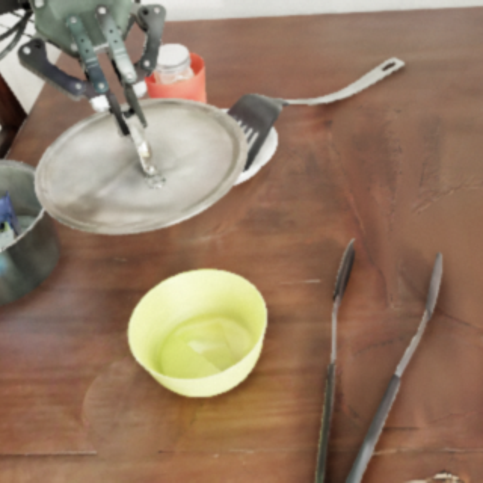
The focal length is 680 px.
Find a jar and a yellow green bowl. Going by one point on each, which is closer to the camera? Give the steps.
Jar: at (163, 77), depth ~ 79.1 cm
Yellow green bowl: at (209, 317), depth ~ 64.2 cm
Depths: 64.2 < 79.1
Closer: yellow green bowl
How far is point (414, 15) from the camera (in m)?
1.038
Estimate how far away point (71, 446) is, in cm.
56.0
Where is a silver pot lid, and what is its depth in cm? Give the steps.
Position in the image: (207, 145)
Edge pixels: (36, 192), (245, 140)
Span in the image = sqrt((245 - 36)**2 + (192 - 140)**2) = 215 px
Physical span ~ 19.0 cm
Distance = focal length * physical span / span in the image = 680 * 19.0 / 215 = 60.1 cm
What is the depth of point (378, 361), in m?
0.599
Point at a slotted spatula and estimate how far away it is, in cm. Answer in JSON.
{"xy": [260, 123], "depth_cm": 79.0}
